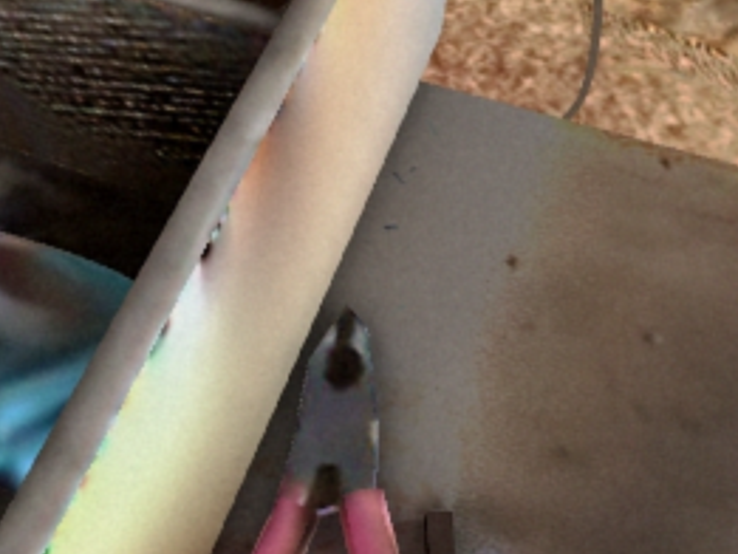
pixel (207,317) further from lens than pixel (434,357)
No.

am i right that pixel (287,66) is further from camera than pixel (711,459)
No.

Tell me the distance from the viewpoint to the pink handled pliers at pixel (346,442). Answer in a sentence.
That's 28.3 cm.

